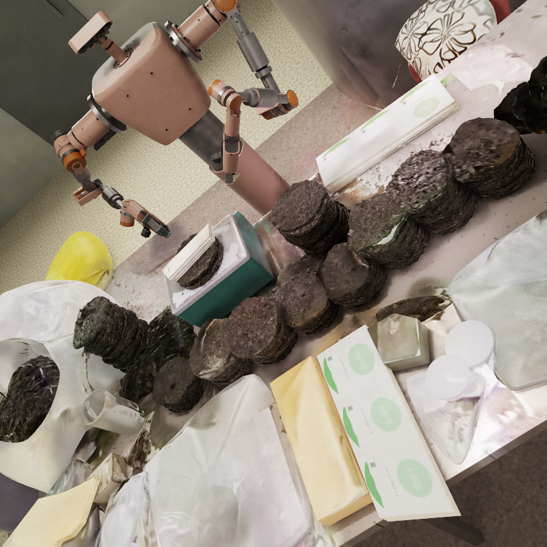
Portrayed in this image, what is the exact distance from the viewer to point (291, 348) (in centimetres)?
192.9

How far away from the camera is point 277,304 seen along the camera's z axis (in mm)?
1913

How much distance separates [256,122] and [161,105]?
1871 mm

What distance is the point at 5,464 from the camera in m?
2.165

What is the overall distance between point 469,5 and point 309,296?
1.354 meters

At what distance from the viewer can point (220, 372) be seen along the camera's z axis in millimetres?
1937

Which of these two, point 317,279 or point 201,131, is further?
point 201,131

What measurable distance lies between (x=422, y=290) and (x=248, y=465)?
70.6 cm

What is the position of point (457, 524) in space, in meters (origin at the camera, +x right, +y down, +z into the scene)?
(0.536, 0.730, 1.827)

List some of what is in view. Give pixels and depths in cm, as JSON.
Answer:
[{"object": "translucent container", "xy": [95, 405], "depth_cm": 216.9}]

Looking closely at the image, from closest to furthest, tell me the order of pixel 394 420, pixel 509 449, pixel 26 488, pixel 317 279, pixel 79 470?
pixel 509 449
pixel 394 420
pixel 317 279
pixel 79 470
pixel 26 488

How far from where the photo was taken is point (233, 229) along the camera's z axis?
6.859 feet

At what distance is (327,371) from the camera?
1.753 m

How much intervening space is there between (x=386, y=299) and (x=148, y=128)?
1.010m

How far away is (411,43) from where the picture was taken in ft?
8.093

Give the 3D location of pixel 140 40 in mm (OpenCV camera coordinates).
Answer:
(-440, -772, 2032)

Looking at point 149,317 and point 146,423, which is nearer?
point 146,423

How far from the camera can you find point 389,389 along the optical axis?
5.247 ft
